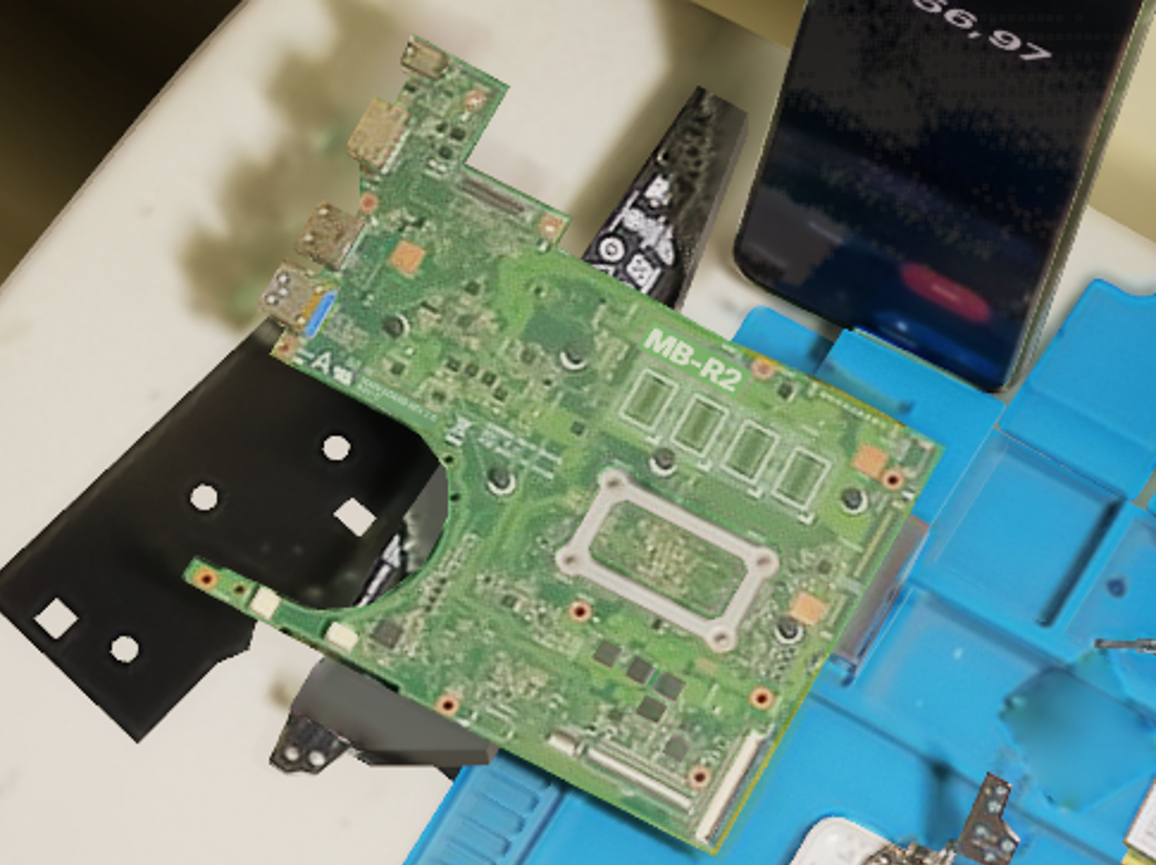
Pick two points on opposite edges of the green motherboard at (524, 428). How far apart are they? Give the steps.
True size ≈ 17.1 cm
Edges: (267, 290), (884, 622)
Apparent size = sqrt((884 - 267)^2 + (622 - 290)^2) = 701 px
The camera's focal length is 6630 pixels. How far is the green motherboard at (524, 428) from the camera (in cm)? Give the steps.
Distance = focal length * true size / apparent size = 6630 * 17.1 / 701 = 161.7 cm
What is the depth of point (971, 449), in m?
1.624
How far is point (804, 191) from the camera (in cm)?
161.2
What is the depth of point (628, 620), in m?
1.601
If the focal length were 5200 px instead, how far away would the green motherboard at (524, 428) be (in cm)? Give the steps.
Distance = focal length * true size / apparent size = 5200 * 17.1 / 701 = 126.8 cm
